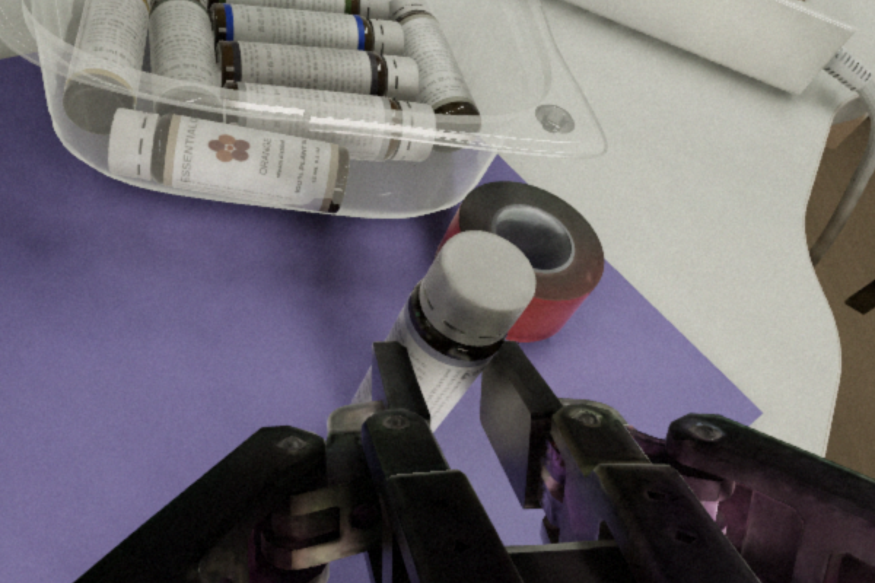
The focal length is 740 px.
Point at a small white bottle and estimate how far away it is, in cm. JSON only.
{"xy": [457, 346], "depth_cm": 15.7}
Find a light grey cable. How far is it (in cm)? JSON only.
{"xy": [866, 163], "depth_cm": 41.2}
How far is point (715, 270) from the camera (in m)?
0.30
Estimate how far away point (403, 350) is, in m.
0.17
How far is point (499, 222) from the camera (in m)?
0.25
